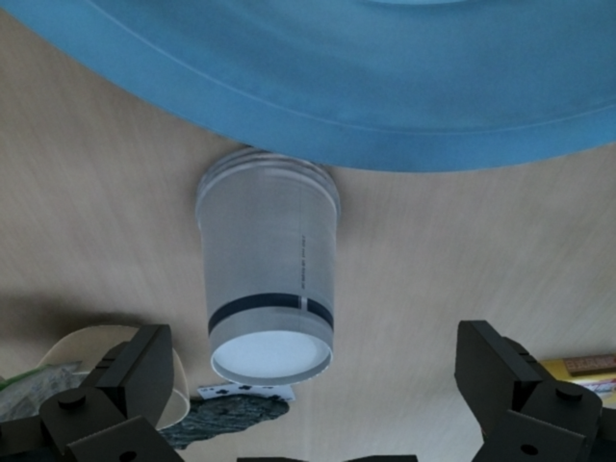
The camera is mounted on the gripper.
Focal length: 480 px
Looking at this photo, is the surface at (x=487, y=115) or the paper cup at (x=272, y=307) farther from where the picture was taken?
the paper cup at (x=272, y=307)
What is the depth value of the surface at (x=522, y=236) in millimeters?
315 millimeters
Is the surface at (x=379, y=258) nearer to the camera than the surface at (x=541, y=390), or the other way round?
the surface at (x=541, y=390)
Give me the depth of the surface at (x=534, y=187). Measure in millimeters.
281 millimeters
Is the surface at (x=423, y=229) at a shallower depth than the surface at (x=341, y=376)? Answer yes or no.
yes
